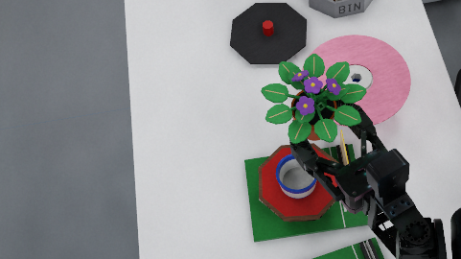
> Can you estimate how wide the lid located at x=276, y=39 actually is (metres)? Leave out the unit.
0.151
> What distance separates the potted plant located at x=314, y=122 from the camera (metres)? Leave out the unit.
1.020
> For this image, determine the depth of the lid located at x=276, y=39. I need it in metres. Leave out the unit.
1.374
